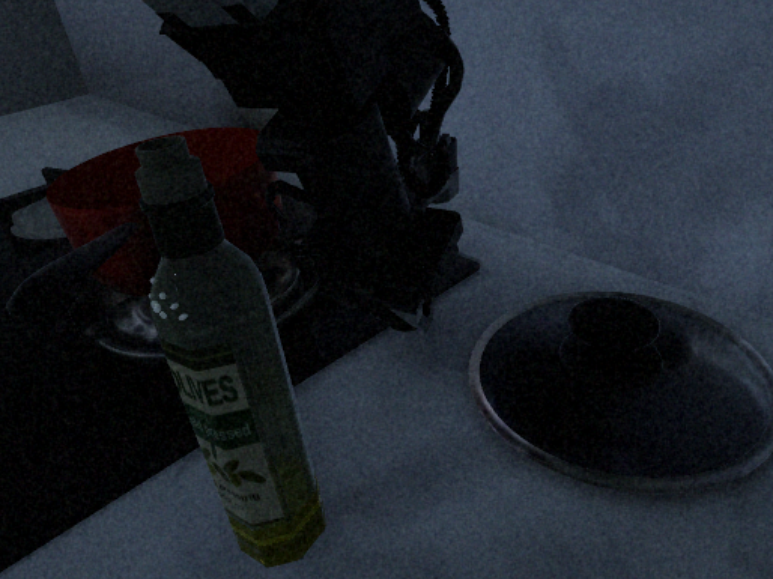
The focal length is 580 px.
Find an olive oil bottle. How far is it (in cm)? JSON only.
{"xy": [254, 488], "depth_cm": 27.5}
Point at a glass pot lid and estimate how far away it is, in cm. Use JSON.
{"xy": [537, 388], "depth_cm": 37.3}
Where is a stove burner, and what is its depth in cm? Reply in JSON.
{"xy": [90, 315], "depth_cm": 49.8}
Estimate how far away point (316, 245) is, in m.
0.33
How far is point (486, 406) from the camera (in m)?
0.37
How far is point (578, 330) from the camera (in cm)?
36.1
